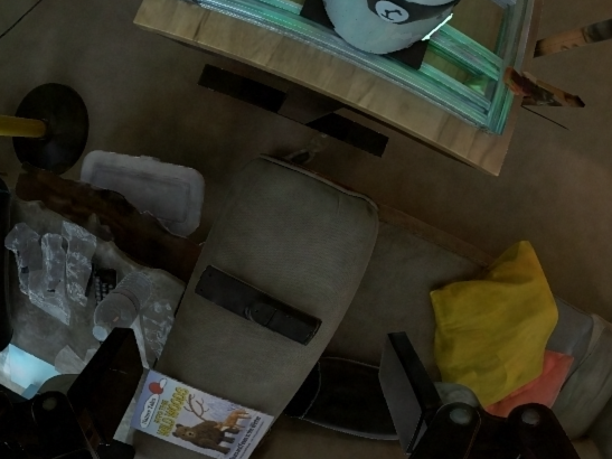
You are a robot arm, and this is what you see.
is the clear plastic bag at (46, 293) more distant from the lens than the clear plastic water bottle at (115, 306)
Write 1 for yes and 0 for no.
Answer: 1
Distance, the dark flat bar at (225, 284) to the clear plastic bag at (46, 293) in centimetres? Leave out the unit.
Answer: 40.6
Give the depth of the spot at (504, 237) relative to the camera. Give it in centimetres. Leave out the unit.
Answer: 138.8
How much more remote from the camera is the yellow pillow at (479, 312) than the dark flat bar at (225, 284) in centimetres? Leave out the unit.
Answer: 29.8
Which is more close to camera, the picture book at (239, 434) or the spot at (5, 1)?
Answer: picture book at (239, 434)
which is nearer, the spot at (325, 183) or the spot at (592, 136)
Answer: spot at (325, 183)
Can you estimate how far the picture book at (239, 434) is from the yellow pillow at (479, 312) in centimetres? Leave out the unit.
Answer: 60.8
